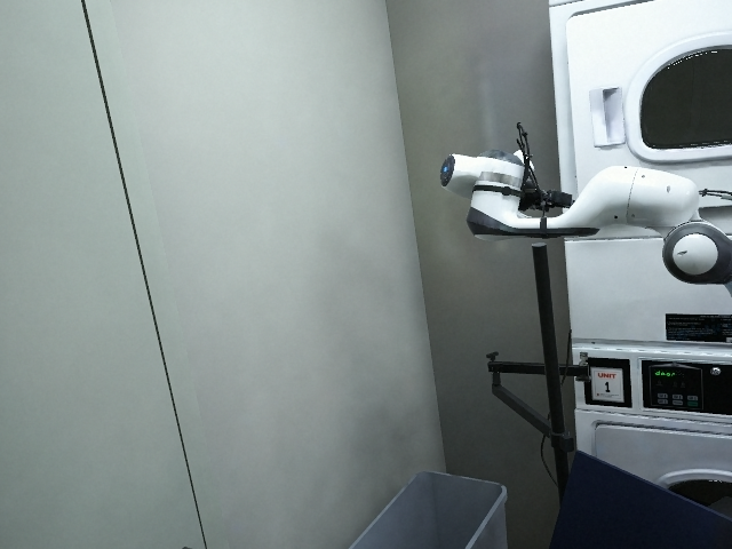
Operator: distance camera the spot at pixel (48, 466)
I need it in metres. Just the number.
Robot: 0.99
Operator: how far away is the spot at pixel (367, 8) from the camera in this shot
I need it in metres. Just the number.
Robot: 1.88
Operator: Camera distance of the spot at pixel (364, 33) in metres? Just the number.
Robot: 1.86
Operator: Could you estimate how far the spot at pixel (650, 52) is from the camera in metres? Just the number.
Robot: 1.45
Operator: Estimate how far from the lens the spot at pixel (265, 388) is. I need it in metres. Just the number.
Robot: 1.46
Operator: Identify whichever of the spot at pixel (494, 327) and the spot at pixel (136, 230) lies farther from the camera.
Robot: spot at pixel (494, 327)
